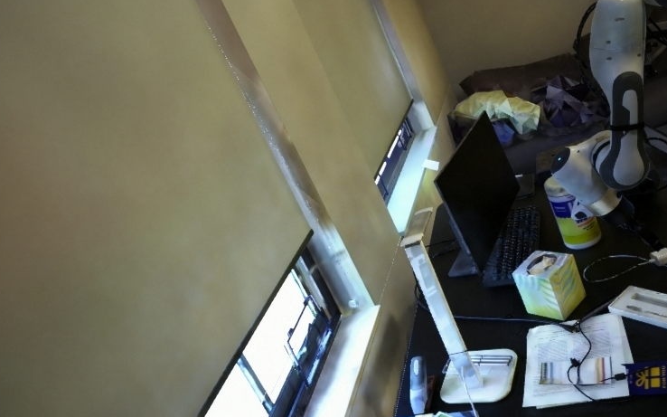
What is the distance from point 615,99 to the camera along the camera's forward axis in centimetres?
126.4

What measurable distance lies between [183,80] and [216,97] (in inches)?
4.78

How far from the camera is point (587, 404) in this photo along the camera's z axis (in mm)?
1233

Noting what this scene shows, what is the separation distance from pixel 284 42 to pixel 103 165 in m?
0.899

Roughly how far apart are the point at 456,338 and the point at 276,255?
501 millimetres

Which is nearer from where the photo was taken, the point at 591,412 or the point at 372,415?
the point at 591,412

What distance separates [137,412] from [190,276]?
0.983ft

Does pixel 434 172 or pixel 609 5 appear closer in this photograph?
pixel 609 5

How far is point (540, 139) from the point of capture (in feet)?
10.866

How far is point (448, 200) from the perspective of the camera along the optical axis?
1621mm

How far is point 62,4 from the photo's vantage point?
3.643 ft

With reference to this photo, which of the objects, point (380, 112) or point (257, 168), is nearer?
point (257, 168)

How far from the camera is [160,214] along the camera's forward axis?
1.190 metres

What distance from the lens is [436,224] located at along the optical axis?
2322 mm

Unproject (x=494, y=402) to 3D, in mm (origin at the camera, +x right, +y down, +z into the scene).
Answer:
(368, 441, 1355)

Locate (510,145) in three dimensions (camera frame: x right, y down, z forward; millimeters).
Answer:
(1022, -366, 3430)

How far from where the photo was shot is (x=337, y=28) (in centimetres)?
248.5
